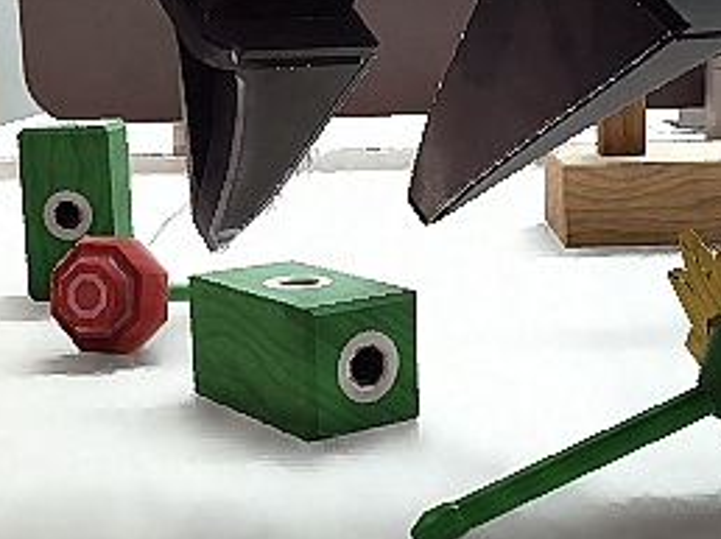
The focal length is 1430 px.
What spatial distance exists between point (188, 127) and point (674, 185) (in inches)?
10.92

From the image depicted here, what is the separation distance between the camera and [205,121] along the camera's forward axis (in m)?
0.269

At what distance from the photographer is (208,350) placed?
324 mm

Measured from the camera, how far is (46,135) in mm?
435

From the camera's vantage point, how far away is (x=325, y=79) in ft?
0.721

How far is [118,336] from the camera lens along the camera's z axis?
14.30 inches

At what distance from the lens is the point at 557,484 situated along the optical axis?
23.3 cm

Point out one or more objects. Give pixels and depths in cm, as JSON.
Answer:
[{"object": "green block", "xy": [359, 353], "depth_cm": 30.4}, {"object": "rose", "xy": [88, 283], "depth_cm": 36.2}]

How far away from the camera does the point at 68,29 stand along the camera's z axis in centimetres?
87.7

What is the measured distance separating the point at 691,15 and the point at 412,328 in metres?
0.088

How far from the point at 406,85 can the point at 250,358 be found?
1.913 ft

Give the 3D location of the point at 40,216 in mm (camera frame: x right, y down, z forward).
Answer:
(-98, -16, 439)

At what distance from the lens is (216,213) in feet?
0.878

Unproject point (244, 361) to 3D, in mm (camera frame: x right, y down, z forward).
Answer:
(-25, 20, 310)
